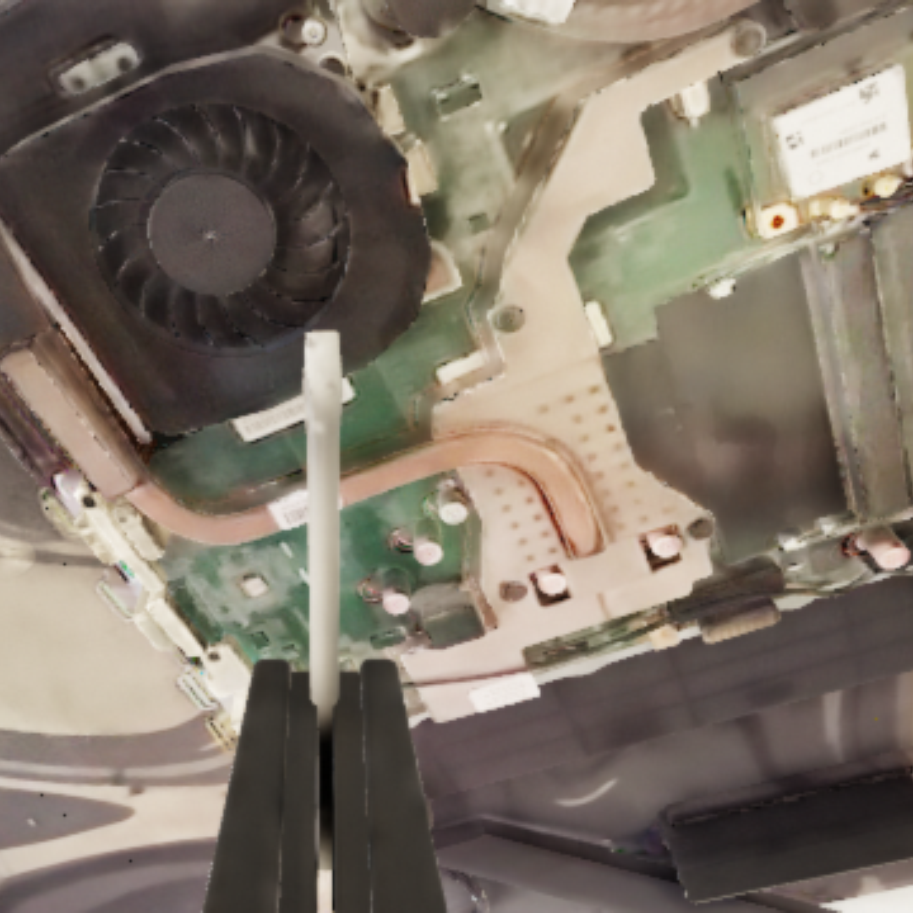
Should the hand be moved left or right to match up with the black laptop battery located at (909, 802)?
Right
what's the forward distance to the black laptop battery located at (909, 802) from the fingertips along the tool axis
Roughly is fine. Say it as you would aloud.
Ten centimetres
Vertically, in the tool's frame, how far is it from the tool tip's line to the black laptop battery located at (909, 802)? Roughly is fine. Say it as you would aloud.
Twelve centimetres down
